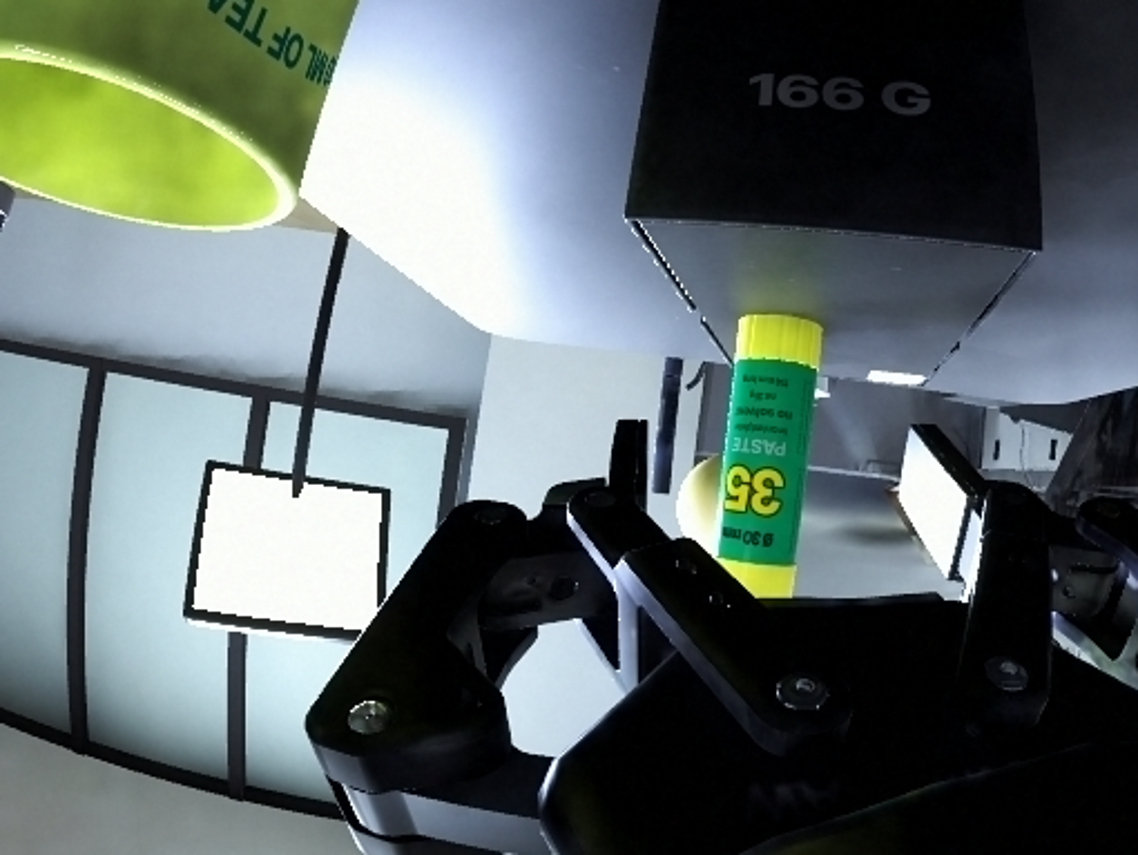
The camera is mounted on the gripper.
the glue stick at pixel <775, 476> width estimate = 1.1 inches.
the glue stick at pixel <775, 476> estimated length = 3.3 inches.
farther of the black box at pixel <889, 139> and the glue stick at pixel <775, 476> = The glue stick.
